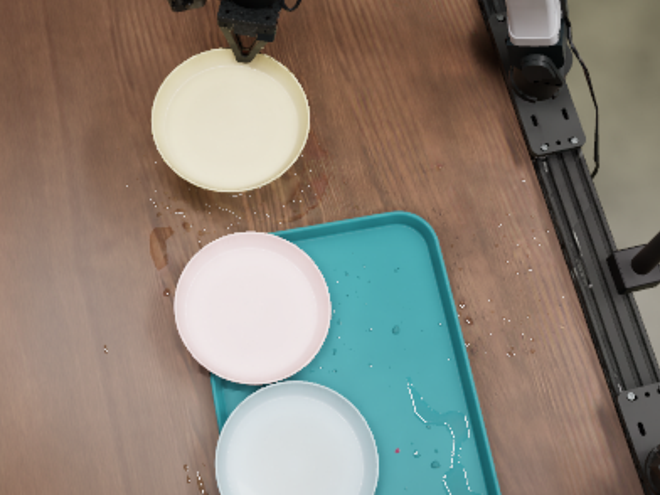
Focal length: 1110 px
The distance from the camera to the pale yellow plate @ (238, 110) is one hundred twenty-nine centimetres.
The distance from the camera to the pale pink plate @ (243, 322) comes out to one hundred thirty centimetres.
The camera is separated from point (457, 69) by one hundred forty-three centimetres.
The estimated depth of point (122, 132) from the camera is one hundred thirty-eight centimetres.
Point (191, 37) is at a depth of one hundred forty-three centimetres.
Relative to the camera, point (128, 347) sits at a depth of one hundred thirty centimetres.
